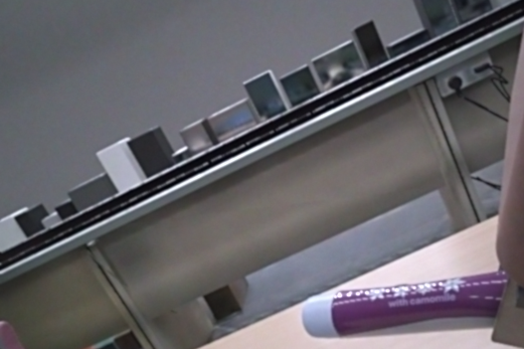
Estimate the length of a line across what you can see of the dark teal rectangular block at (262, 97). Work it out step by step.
True size ~ 9.7 cm
Edges: (252, 103), (280, 89)
Size in the image = sqrt((280 - 252)**2 + (103 - 89)**2) = 31 px
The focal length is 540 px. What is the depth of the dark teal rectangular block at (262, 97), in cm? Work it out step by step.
Distance from the camera = focal length * true size / size in the image = 540 * 9.7 / 31 = 169.0 cm
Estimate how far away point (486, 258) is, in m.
0.531
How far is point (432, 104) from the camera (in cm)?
162.7
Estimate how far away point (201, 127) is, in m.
1.717
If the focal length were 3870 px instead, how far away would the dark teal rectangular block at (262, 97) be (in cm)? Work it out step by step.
Distance from the camera = focal length * true size / size in the image = 3870 * 9.7 / 31 = 1210.9 cm
